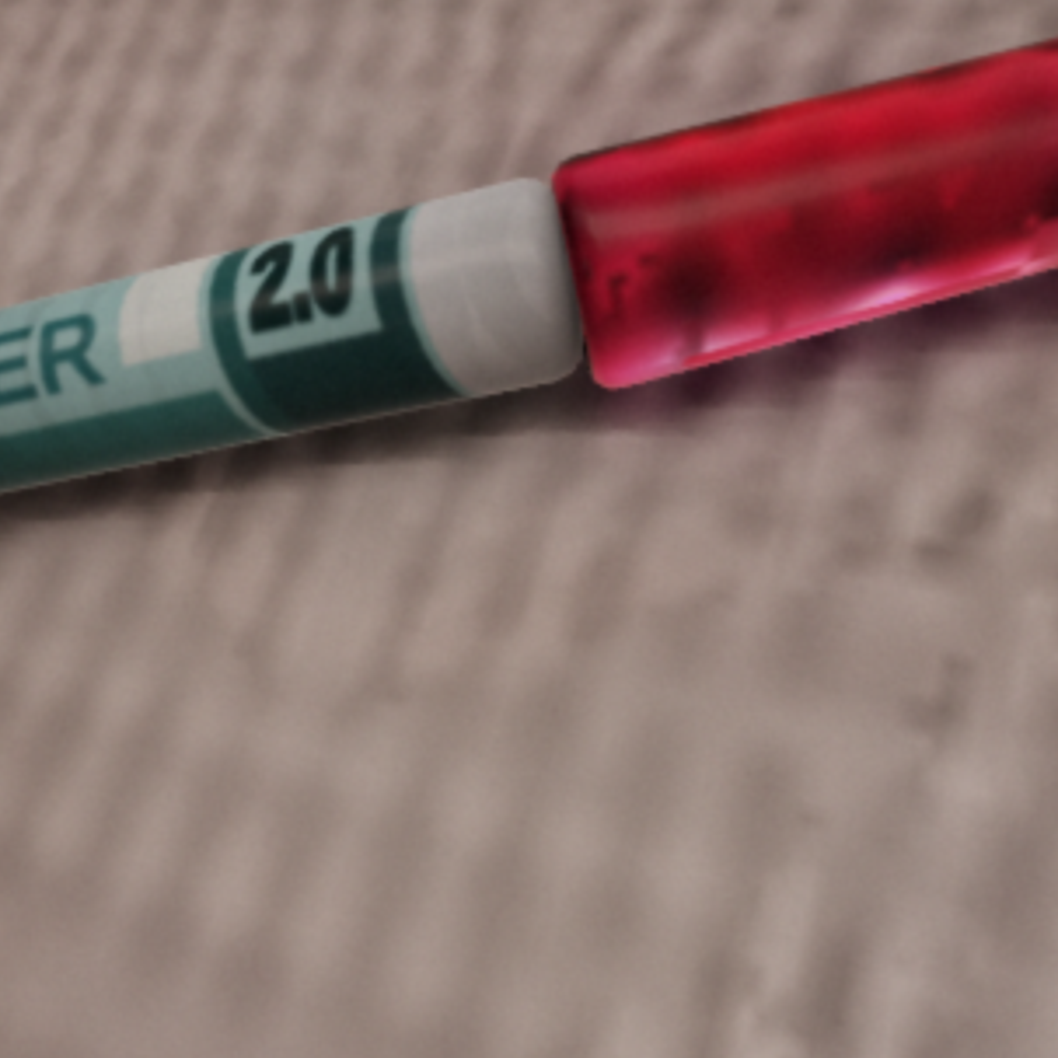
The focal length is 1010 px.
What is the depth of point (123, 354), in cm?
8.2
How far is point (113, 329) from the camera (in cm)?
8.3
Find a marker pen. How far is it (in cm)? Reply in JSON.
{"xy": [253, 309], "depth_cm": 8.0}
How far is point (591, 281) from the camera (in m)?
0.07
